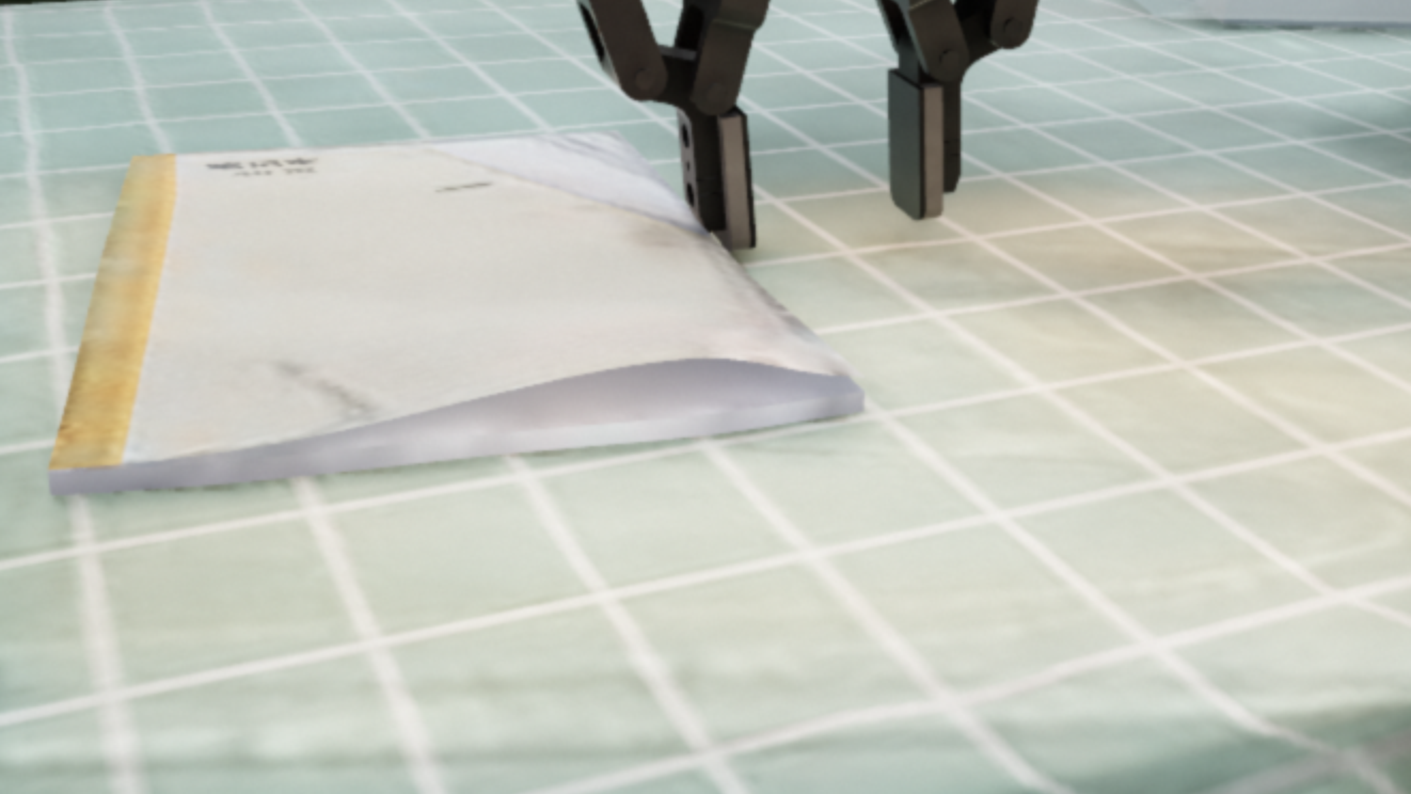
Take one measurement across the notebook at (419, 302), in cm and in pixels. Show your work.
Real size ≈ 15.1 cm
Endpoints: (83, 326), (753, 279)
Size in the image = sqrt((753 - 83)^2 + (326 - 279)^2) = 672 px
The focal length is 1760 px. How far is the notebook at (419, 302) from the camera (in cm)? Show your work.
Depth = focal length * real size / size in the image = 1760 * 15.1 / 672 = 39.5 cm
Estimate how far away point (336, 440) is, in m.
0.337
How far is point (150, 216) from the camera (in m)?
0.458
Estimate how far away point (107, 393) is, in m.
0.353
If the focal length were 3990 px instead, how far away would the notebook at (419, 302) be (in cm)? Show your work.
Depth = focal length * real size / size in the image = 3990 * 15.1 / 672 = 89.7 cm
